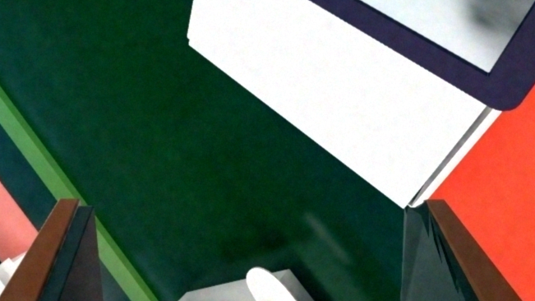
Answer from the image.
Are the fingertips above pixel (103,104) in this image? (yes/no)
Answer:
no
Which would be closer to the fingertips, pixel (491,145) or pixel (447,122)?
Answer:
pixel (447,122)
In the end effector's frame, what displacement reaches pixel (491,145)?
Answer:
right: 10.1 cm, then down: 3.0 cm, then forward: 10.6 cm
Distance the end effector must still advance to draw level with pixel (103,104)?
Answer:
30.8 cm
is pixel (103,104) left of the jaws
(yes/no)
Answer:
yes
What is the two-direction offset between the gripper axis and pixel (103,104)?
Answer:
left: 9.8 cm, then down: 10.2 cm
